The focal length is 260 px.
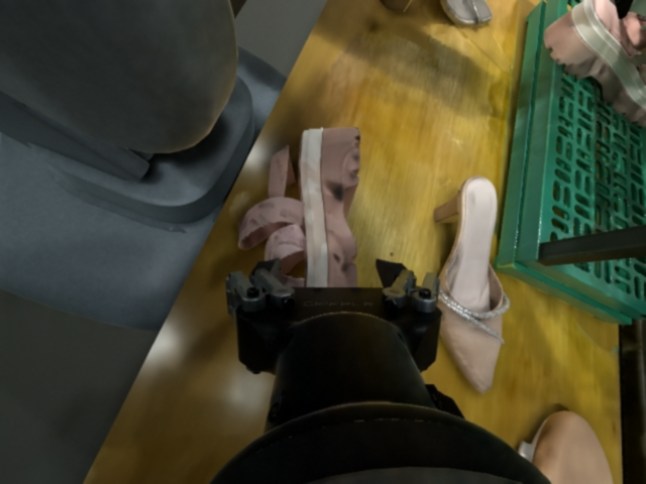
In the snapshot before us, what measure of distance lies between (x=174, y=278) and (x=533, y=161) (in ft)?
1.835

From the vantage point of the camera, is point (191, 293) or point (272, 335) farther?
point (191, 293)

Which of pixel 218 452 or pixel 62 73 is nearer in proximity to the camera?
pixel 62 73

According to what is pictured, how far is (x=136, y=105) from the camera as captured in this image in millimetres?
102

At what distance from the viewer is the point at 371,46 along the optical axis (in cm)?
42.5

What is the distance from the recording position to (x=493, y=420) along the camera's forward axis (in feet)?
1.127

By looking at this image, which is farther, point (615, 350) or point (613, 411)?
point (615, 350)

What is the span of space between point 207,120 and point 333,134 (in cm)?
17.4

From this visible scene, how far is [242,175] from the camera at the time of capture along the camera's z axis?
316mm

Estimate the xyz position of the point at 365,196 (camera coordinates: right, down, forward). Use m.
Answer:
(0.059, -0.063, 0.361)

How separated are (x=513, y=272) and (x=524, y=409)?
0.615ft

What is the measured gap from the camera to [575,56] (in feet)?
1.391

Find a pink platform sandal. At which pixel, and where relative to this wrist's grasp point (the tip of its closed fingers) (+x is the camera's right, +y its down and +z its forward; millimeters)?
(319, 223), offset (-8, -32, 6)

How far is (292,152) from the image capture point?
342 mm

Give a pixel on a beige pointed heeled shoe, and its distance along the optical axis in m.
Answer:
[461,292], 0.350 m

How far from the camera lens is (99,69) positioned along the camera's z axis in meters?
0.089

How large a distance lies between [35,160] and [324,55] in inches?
16.79

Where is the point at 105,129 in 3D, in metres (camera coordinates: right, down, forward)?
(-0.107, -0.055, 0.130)

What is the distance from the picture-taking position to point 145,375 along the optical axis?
0.247 metres
